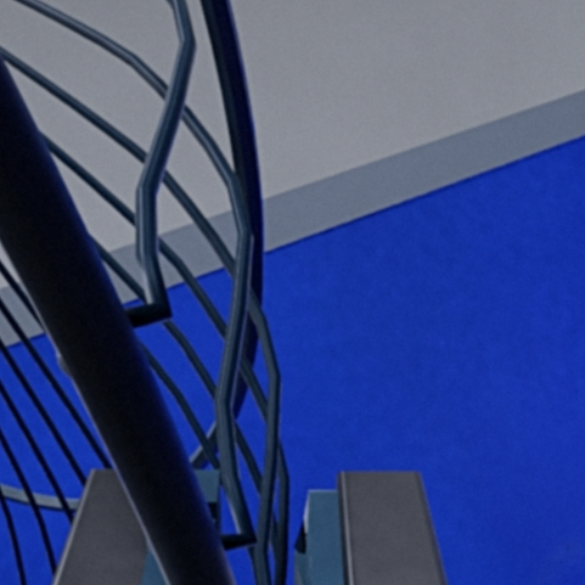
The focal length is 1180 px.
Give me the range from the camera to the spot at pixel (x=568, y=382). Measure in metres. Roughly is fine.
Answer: 0.50 m
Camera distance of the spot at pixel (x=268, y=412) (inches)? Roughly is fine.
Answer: 3 in
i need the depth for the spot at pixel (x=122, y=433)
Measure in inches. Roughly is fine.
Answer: 2 in
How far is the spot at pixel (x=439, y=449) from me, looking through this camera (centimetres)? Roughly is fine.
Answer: 47 cm
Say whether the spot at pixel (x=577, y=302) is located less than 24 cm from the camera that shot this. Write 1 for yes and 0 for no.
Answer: 0
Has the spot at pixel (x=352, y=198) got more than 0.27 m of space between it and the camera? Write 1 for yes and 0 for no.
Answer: 1
